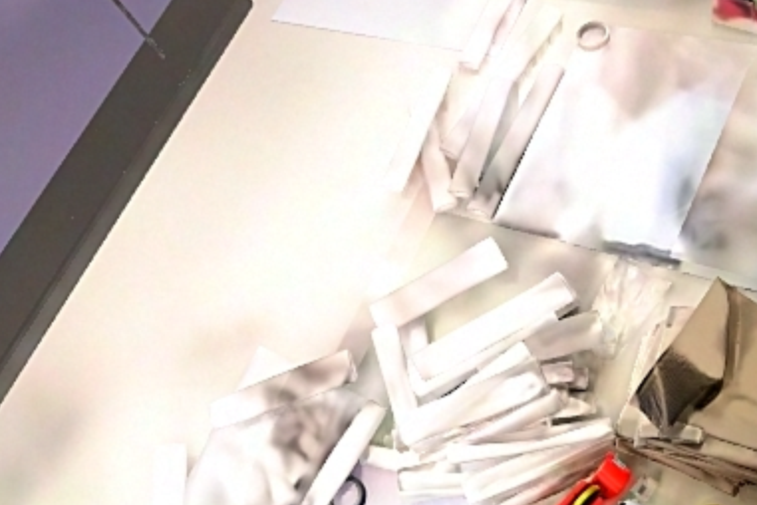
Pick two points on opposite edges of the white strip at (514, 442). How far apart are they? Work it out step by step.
Actual size ≈ 37.5 cm
Opposite edges: (447, 454), (613, 426)
Apparent size = sqrt((613 - 447)^2 + (454 - 426)^2) = 168 px
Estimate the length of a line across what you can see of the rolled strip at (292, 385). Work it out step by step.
Actual size ≈ 39.1 cm
Opposite edges: (210, 415), (353, 364)
Apparent size = sqrt((353 - 210)^2 + (415 - 364)^2) = 152 px
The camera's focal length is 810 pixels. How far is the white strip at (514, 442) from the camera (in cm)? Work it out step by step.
Distance from the camera = focal length * actual size / apparent size = 810 * 37.5 / 168 = 180.8 cm
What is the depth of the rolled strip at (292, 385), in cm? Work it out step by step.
Distance from the camera = focal length * actual size / apparent size = 810 * 39.1 / 152 = 208.4 cm
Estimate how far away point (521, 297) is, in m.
1.91
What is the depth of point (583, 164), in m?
2.22
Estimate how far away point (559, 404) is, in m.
1.83
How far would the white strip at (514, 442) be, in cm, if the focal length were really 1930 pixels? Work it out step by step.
Distance from the camera = focal length * actual size / apparent size = 1930 * 37.5 / 168 = 430.8 cm
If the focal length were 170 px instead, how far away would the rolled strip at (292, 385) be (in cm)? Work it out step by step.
Distance from the camera = focal length * actual size / apparent size = 170 * 39.1 / 152 = 43.7 cm
